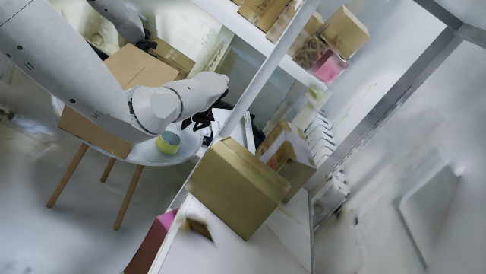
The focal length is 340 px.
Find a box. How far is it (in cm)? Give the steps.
Pixel: (335, 30)
Opposite edges: (330, 48), (358, 20)
Size in the image = √((358 − 330)² + (48 − 20)²) = 40 px
True size ≈ 15.7 cm
Depth = focal length × true size ÷ size in the image = 340 × 15.7 ÷ 40 = 133.4 cm
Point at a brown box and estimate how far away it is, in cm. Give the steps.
Pixel: (232, 201)
Opposite edges: (201, 159), (270, 214)
Size in the image = √((270 − 201)² + (214 − 159)²) = 88 px
True size ≈ 19.5 cm
Depth = focal length × true size ÷ size in the image = 340 × 19.5 ÷ 88 = 75.3 cm
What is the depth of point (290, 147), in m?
0.961
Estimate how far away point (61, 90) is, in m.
0.583
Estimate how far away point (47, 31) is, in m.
0.537
